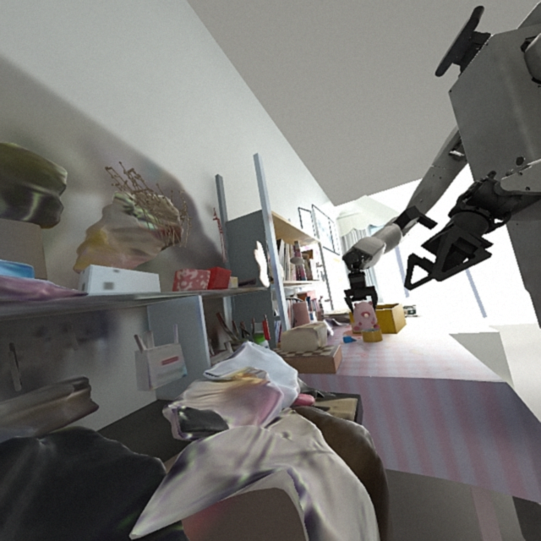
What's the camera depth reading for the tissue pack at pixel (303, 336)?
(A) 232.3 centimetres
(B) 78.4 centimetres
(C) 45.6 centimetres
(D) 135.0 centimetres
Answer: B
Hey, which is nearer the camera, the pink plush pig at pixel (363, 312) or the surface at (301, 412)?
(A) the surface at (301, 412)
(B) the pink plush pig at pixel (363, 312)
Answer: A
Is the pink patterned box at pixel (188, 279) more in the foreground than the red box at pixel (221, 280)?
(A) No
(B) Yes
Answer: B
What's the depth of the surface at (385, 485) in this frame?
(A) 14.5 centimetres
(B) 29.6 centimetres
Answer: B
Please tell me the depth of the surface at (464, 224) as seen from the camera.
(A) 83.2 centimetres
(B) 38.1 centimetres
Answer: B
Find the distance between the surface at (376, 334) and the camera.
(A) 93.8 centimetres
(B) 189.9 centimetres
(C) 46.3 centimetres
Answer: A
